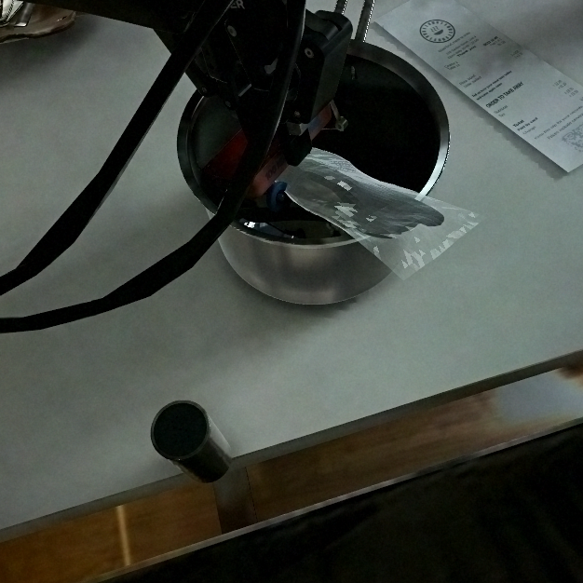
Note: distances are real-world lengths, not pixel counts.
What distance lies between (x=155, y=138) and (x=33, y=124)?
0.12m

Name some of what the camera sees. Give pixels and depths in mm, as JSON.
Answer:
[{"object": "steel cylinder", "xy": [183, 427], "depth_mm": 300}, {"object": "till receipt", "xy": [505, 63], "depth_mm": 517}]

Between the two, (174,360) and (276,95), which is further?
(174,360)

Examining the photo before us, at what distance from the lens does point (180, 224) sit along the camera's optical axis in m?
0.46

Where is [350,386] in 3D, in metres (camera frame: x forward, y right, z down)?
(0.388, 0.041, 0.066)

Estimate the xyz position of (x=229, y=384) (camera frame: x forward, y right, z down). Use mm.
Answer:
(393, -43, 65)

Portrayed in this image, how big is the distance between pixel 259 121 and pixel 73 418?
0.960 ft

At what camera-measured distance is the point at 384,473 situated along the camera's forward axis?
3.492ft

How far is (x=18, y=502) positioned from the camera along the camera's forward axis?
14.34 inches

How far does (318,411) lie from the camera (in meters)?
0.38

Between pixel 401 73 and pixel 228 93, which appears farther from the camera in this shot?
pixel 401 73

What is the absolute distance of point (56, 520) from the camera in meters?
0.37

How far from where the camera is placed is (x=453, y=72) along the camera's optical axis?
516 millimetres

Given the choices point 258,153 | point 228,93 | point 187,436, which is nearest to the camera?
point 258,153

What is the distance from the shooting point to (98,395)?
395 mm

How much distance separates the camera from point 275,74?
176 mm

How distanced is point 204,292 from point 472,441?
0.83m

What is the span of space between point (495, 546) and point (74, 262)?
456 mm
